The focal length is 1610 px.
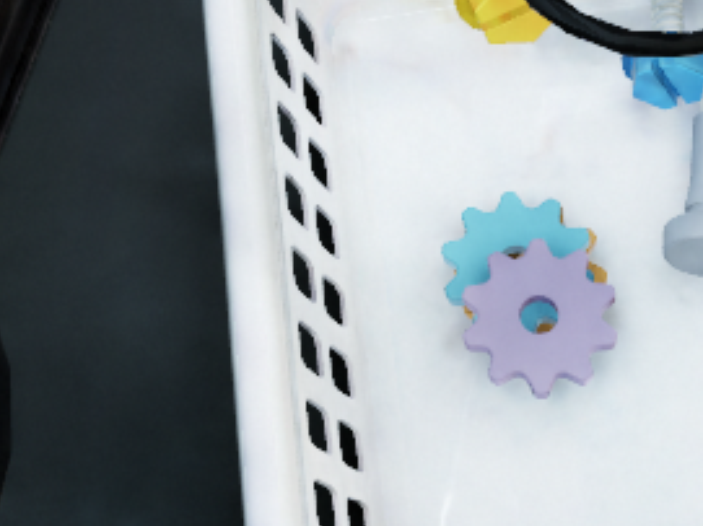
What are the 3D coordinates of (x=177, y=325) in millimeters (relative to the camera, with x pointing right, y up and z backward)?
(-65, -23, -599)

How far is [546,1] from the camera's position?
0.32 meters

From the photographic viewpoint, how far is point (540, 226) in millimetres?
566

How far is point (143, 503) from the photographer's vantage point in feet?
1.91

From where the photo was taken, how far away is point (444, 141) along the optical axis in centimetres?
59.9

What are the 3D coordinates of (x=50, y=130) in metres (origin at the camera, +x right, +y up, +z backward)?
(-0.118, 0.052, -0.628)

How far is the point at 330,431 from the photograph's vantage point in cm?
52.0

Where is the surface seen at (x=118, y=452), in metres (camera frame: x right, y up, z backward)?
(-0.085, -0.069, -0.589)

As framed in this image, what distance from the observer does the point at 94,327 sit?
603 millimetres

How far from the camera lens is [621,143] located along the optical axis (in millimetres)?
589

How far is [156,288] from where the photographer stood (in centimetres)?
60.4

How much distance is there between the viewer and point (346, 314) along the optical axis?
56.8 centimetres
